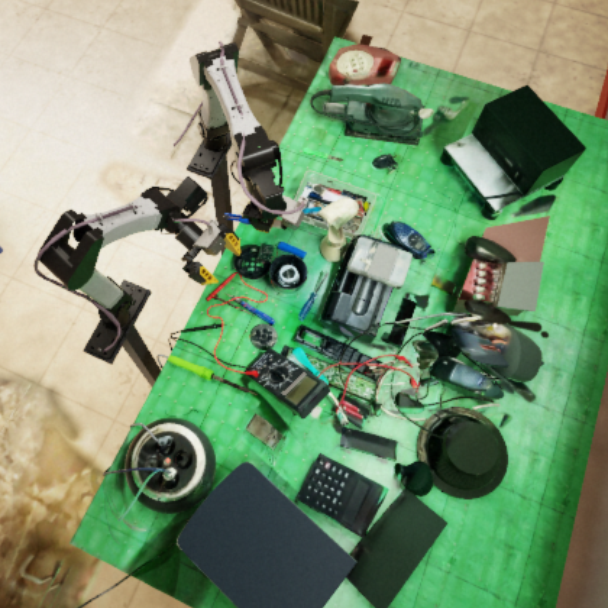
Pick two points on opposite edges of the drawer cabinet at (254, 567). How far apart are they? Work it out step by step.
Real size ≈ 19.7 cm
Edges: (227, 597), (305, 513)
Size in pixels = √((305 − 227)² + (597 − 513)²) = 115 px
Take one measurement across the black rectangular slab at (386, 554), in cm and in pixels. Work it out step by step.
Real size ≈ 23.0 cm
Edges: (360, 592), (424, 503)
Size in pixels = √((424 − 360)² + (592 − 503)²) = 110 px
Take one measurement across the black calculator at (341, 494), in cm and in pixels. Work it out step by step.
Real size ≈ 16.5 cm
Edges: (307, 476), (376, 513)
Size in pixels = √((376 − 307)² + (513 − 476)²) = 78 px
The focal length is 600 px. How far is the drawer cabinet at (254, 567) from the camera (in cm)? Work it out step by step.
Depth = focal length × real size ÷ size in pixels = 600 × 19.7 ÷ 115 = 102.8 cm
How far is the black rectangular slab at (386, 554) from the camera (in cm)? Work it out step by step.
Depth = focal length × real size ÷ size in pixels = 600 × 23.0 ÷ 110 = 125.5 cm
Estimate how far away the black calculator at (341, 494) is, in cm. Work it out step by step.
Depth = focal length × real size ÷ size in pixels = 600 × 16.5 ÷ 78 = 126.9 cm
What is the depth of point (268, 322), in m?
1.501
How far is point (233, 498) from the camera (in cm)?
112.0
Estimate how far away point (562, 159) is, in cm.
149.2
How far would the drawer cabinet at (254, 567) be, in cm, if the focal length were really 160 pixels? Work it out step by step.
Depth = focal length × real size ÷ size in pixels = 160 × 19.7 ÷ 115 = 27.4 cm
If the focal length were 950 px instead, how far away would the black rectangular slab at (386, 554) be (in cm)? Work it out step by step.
Depth = focal length × real size ÷ size in pixels = 950 × 23.0 ÷ 110 = 198.6 cm
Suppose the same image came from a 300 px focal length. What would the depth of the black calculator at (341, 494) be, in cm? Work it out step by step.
Depth = focal length × real size ÷ size in pixels = 300 × 16.5 ÷ 78 = 63.5 cm
